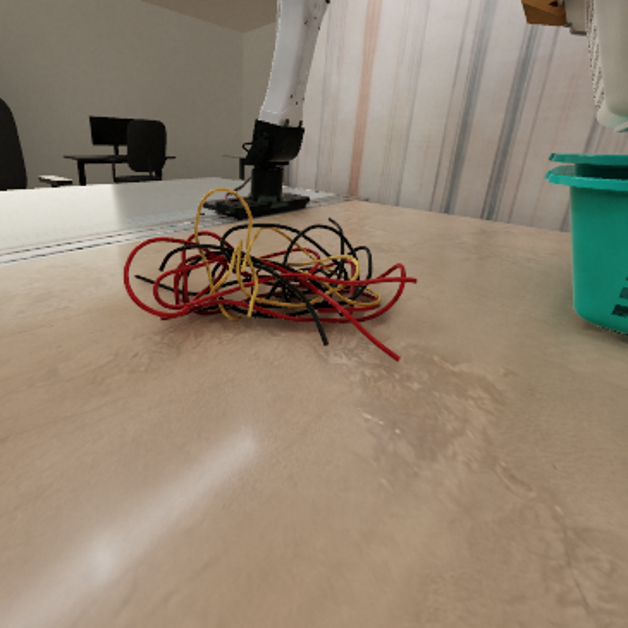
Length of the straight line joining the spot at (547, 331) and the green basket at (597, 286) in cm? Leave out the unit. 4.3
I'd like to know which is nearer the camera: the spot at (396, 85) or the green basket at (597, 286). green basket at (597, 286)
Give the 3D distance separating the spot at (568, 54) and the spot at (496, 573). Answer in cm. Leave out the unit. 71.9
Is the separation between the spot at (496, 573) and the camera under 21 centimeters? Yes.
